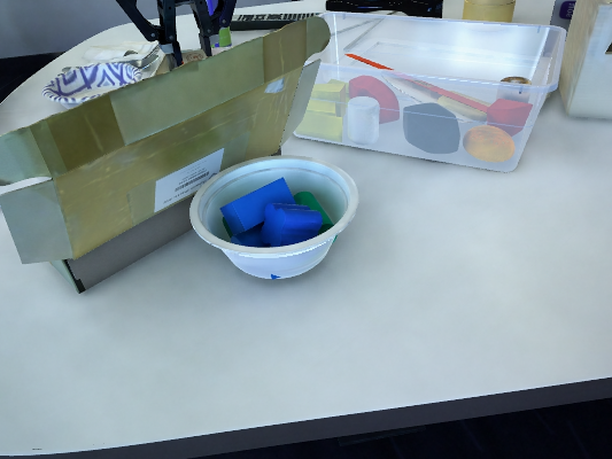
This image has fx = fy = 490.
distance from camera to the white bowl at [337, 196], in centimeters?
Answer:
47.9
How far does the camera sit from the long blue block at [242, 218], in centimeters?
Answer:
44.1
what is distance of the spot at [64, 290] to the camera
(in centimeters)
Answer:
46.2
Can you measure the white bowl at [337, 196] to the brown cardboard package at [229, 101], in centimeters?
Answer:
13.7
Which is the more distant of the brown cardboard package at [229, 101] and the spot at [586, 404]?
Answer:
spot at [586, 404]
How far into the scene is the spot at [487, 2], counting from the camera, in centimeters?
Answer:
92.2
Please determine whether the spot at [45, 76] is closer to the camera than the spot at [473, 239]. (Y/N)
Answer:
N
